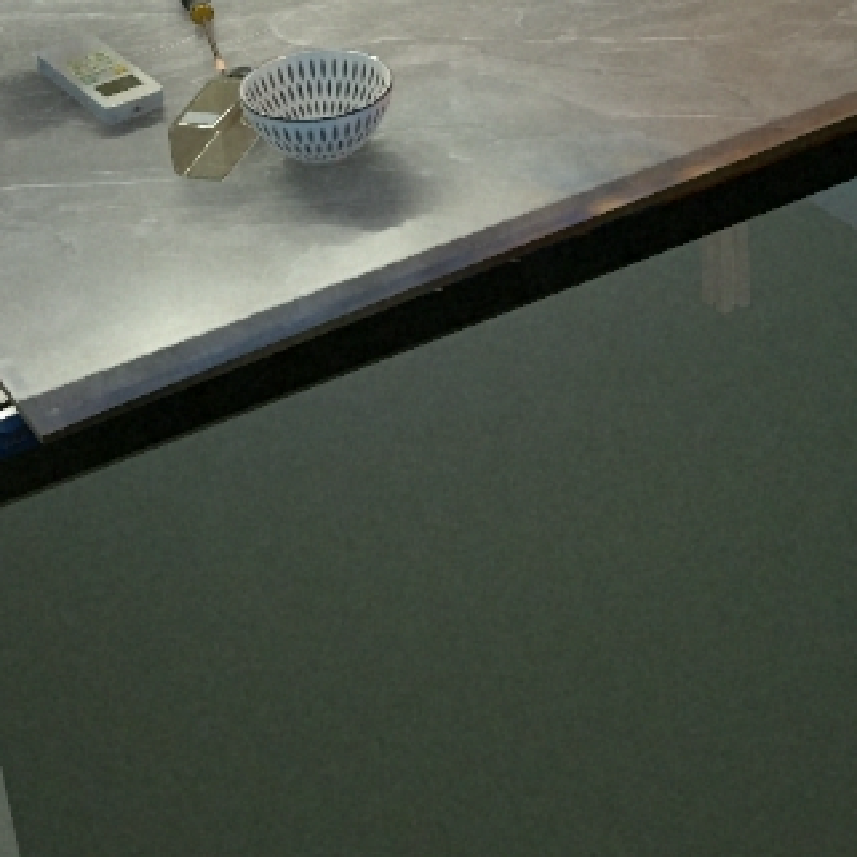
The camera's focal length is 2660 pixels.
To grasp the white bowl, the gripper must open about 0.3 feet.
From the viewpoint of this photo, the white bowl is 6.6 feet away.
